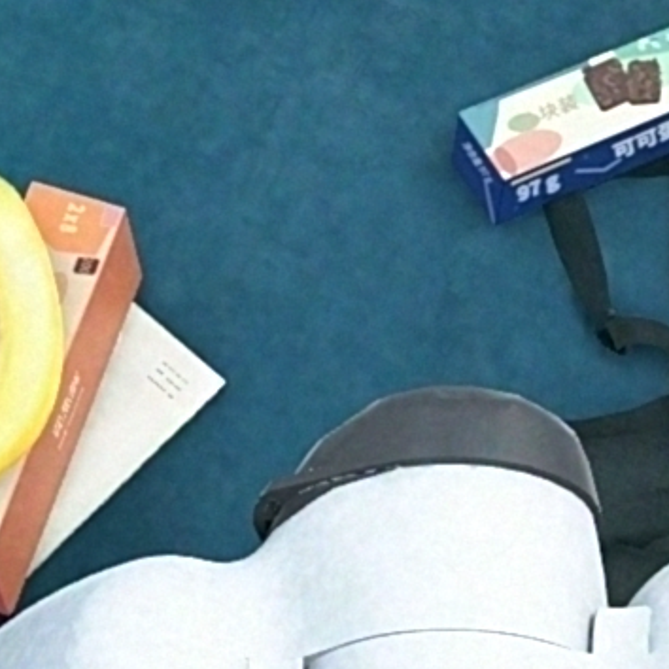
- the surface at [488, 6] range from camera: 1.82 m.
- farther item, the surface at [392, 475] vs the yellow banana at [8, 267]: The yellow banana at [8, 267].
- 3D distance between the yellow banana at [8, 267] and the snack box at [583, 138]: 0.36 m.
- the snack box at [583, 138] camera distance: 1.73 m.
- the surface at [573, 526] vs the surface at [547, 82] nearer: The surface at [573, 526].
- viewer distance to the surface at [25, 358]: 1.56 m.
